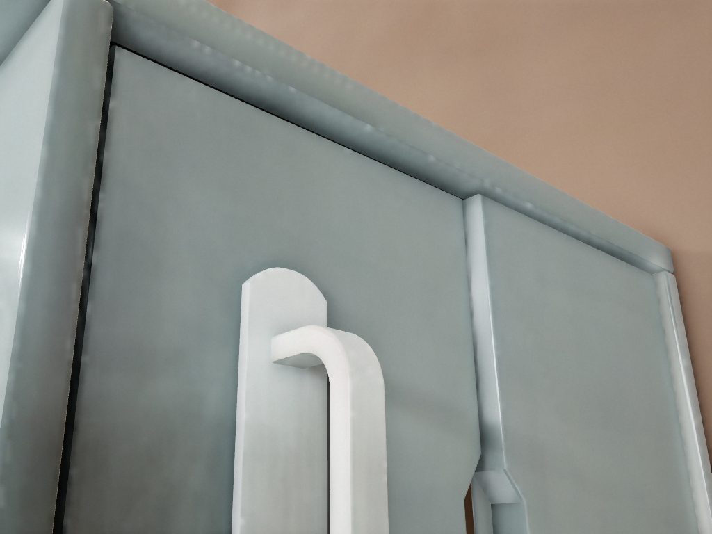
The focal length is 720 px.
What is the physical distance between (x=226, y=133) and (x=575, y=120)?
308 millimetres

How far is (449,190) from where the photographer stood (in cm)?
28.6

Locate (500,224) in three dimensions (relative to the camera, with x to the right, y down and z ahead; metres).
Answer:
(0.058, -0.017, 0.289)

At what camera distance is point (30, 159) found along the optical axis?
16.1 cm

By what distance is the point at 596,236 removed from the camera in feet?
1.103

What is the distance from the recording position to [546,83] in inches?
18.93

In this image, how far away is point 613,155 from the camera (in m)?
0.431

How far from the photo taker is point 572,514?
0.268 m

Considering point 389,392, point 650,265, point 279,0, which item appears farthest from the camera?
point 279,0

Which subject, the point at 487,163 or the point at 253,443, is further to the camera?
the point at 487,163

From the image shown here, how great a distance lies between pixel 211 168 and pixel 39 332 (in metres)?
0.074

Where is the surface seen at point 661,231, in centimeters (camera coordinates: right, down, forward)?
(16.9, -2.0, 39.9)

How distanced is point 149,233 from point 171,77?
4.8cm

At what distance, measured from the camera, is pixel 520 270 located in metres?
0.289

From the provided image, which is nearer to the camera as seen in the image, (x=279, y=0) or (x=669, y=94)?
(x=669, y=94)

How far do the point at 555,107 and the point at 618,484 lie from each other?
0.857ft

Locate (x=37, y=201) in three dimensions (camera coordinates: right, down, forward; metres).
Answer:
(-0.068, -0.014, 0.154)

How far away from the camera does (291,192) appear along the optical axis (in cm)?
22.3

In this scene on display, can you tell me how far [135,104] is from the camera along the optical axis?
0.629 feet

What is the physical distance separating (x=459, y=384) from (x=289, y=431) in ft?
0.269

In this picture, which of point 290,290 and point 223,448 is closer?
point 223,448

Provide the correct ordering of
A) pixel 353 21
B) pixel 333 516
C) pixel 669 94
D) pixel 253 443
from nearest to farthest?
1. pixel 333 516
2. pixel 253 443
3. pixel 669 94
4. pixel 353 21

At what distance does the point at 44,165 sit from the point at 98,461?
0.216 ft
